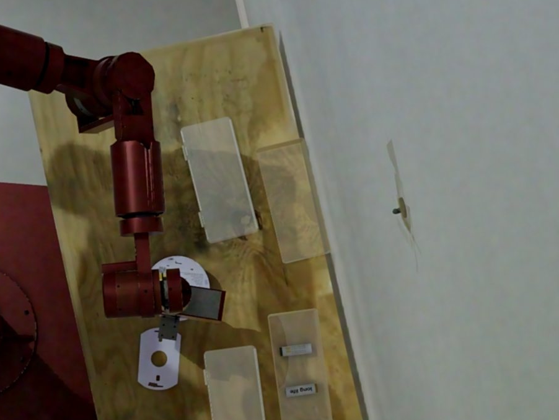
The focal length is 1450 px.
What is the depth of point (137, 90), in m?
1.889
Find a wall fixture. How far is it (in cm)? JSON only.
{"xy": [402, 201], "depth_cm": 141.7}
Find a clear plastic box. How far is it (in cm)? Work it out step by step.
Pixel: (279, 162)
Edges: (279, 142), (307, 257)
Span in pixels = √((307 - 279)² + (257 - 142)²) = 118 px
Real span ≈ 18.1 cm
Depth = focal length × real span / span in pixels = 1450 × 18.1 / 118 = 222.4 cm
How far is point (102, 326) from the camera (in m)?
2.213
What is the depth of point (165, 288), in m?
1.845
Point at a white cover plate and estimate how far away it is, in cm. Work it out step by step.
Pixel: (167, 382)
Edges: (139, 357), (179, 360)
Span in pixels = √((179 - 139)² + (360 - 357)²) = 40 px
Real span ≈ 6.0 cm
Depth = focal length × real span / span in pixels = 1450 × 6.0 / 40 = 217.5 cm
